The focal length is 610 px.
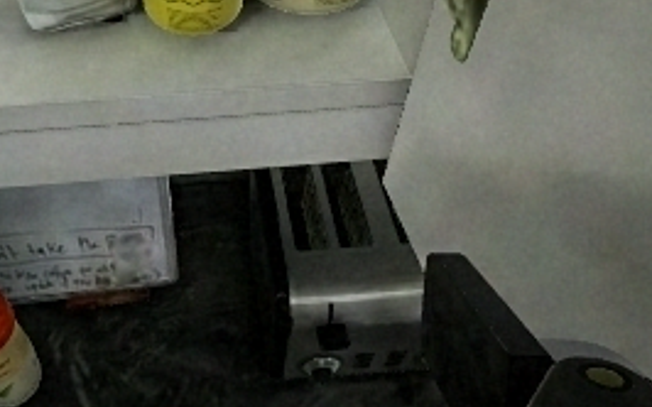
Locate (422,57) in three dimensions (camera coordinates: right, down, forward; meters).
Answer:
(0.046, -0.072, 0.304)

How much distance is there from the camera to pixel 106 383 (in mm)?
738

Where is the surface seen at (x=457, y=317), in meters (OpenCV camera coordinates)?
(0.021, 0.019, 0.110)

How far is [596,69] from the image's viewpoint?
199 mm

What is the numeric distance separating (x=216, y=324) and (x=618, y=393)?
2.489 feet

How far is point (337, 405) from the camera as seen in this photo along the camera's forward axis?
76.8 centimetres

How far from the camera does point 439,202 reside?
12.43 inches

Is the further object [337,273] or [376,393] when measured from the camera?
[376,393]

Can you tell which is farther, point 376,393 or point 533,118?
point 376,393

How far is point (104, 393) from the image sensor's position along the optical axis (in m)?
0.731

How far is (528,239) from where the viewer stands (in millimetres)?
251

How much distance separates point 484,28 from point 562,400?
0.198 m

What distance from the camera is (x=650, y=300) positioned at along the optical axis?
199 mm

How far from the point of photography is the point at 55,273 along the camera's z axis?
76.4 cm

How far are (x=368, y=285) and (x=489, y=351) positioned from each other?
1.852 feet

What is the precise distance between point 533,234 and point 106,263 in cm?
64.5

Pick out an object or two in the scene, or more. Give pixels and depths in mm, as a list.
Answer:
- creamer bottle (15, 373): 654 mm
